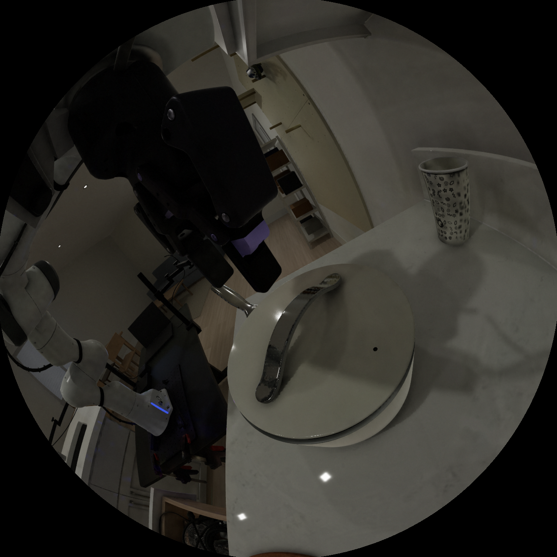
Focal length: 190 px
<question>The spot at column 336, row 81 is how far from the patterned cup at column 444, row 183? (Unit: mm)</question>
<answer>586</answer>
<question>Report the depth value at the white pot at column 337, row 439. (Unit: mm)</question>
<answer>100</answer>
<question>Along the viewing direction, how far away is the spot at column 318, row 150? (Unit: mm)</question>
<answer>1051</answer>
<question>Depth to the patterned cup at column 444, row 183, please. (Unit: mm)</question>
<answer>202</answer>
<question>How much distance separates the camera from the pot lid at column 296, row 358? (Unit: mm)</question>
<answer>171</answer>
